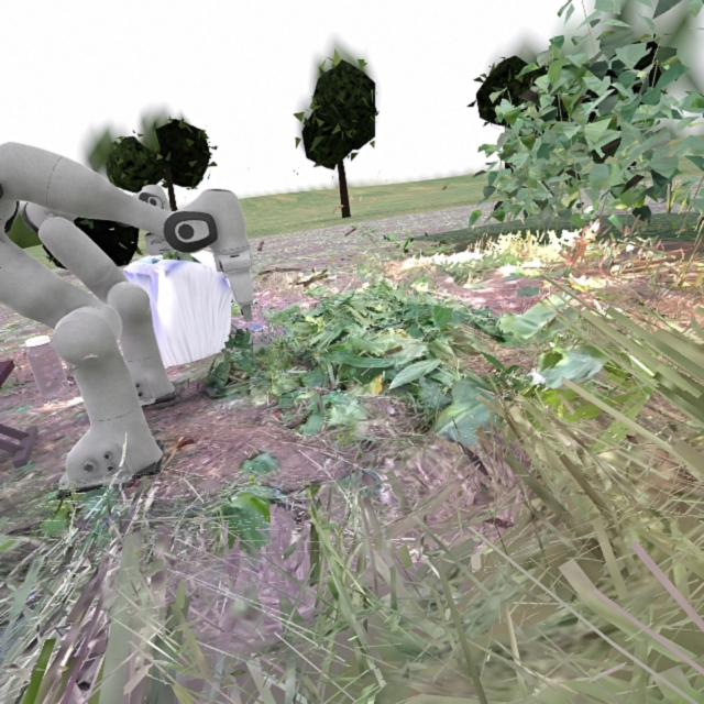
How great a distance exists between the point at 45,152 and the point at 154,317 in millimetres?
1018

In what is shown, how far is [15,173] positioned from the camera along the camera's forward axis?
87.9 centimetres

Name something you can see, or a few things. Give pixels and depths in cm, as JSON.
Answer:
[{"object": "long green leaf", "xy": [358, 362], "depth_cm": 139.0}, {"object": "low folding stool", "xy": [22, 451], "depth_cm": 127.1}]

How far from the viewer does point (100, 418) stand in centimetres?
103.2

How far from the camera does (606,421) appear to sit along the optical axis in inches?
33.06

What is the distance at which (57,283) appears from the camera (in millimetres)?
971

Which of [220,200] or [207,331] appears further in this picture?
[207,331]

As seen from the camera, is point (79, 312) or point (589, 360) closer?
point (589, 360)

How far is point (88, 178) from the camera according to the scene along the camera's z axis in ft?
3.05

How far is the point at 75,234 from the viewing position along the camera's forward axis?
4.400ft

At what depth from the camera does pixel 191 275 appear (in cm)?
180.1

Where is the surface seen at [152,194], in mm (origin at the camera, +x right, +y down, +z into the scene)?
(-754, -596, 1752)

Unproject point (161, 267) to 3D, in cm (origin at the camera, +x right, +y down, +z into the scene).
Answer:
(-72.4, -31.9, 176.1)

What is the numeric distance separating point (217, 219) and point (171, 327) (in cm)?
97.7

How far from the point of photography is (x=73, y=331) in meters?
0.91

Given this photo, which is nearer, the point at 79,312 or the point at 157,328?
the point at 79,312

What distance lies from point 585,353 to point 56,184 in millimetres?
1024

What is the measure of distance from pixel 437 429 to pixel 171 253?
1.36 meters
